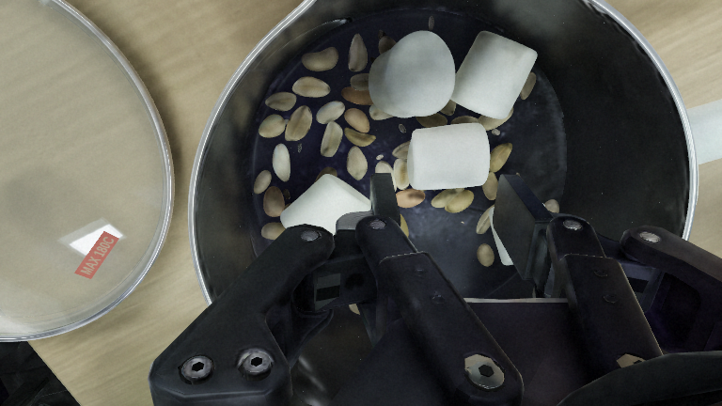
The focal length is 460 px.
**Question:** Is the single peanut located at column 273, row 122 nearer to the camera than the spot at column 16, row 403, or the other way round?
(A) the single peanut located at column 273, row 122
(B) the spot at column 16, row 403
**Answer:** A

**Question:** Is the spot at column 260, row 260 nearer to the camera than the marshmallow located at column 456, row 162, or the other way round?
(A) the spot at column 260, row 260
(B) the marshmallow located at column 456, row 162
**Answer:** A

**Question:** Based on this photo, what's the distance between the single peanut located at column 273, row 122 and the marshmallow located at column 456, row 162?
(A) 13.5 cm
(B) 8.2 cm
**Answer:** B

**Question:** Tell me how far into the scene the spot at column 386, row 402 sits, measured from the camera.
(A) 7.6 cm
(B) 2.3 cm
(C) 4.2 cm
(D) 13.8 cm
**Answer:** A

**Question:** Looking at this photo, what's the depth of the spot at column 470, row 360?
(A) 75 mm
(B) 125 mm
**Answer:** A

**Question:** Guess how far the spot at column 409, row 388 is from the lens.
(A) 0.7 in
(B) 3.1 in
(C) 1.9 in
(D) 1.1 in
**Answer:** B

